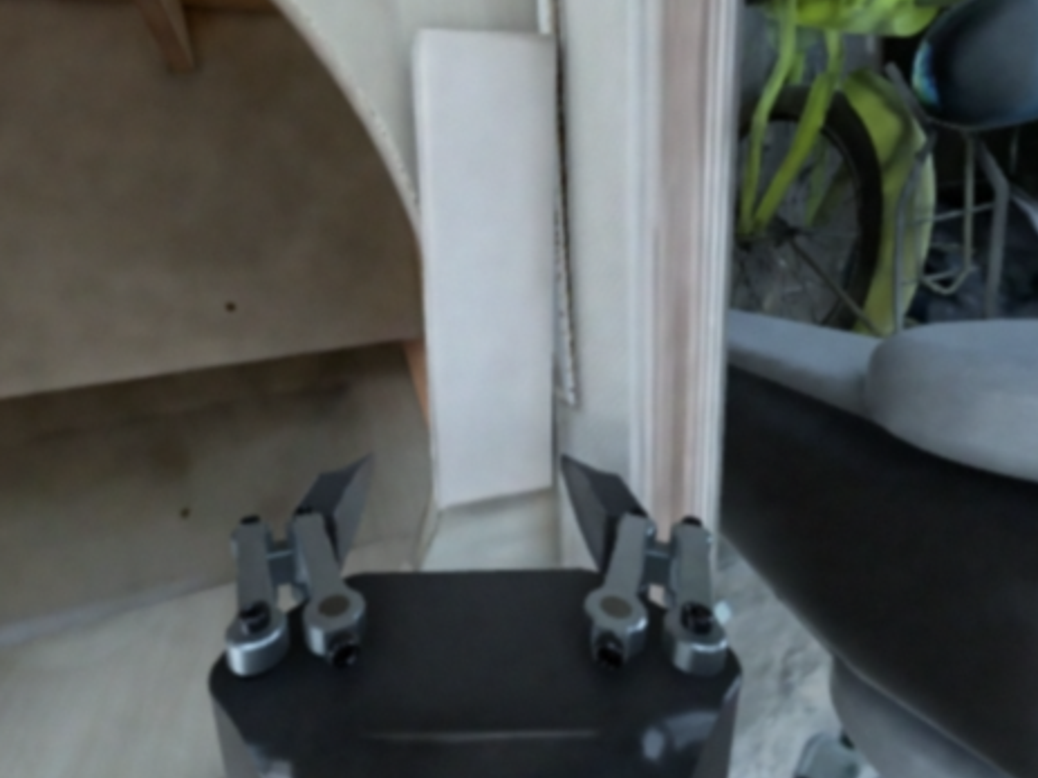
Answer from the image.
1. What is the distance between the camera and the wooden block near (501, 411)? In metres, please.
Maybe 0.192 metres.
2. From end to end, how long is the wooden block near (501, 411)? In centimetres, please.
Around 17.5 centimetres, longest side.
